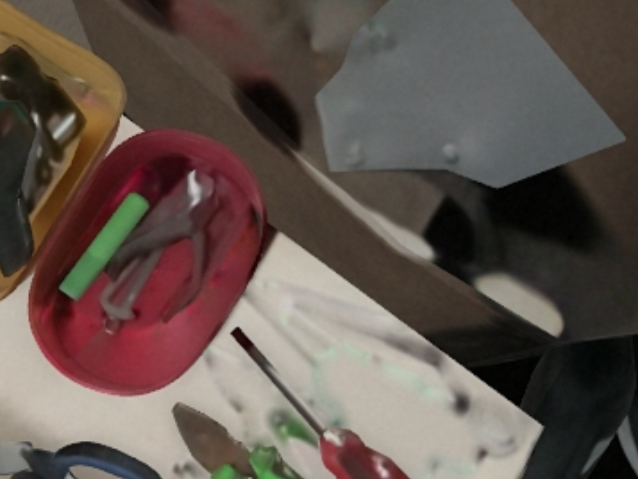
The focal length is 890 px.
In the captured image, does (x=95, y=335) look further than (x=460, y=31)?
No

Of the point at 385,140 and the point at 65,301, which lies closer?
the point at 65,301

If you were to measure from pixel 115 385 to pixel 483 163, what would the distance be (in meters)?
0.32

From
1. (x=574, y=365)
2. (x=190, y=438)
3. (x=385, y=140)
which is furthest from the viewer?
(x=574, y=365)

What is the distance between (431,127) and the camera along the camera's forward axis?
27.06 inches

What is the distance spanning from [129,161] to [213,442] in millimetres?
200

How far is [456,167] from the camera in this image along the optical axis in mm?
697

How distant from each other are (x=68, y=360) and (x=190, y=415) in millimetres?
88

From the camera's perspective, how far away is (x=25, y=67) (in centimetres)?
62.1

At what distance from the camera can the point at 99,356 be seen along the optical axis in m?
0.61

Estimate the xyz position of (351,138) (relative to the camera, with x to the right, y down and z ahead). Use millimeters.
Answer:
(25, -77, 683)

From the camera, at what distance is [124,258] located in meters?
0.62

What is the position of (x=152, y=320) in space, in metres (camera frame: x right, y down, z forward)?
(-0.115, 0.056, 0.614)

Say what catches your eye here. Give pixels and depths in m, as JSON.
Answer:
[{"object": "grey metal tools", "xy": [138, 265], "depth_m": 0.614}, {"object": "red oval tub", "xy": [93, 351], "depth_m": 0.606}, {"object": "grey sheet", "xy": [492, 124], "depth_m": 0.693}]

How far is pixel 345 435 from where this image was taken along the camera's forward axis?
0.58m

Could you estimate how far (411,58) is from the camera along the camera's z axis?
2.263ft

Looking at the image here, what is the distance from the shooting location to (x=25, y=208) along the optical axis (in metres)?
0.60

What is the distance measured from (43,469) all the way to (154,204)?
0.632ft
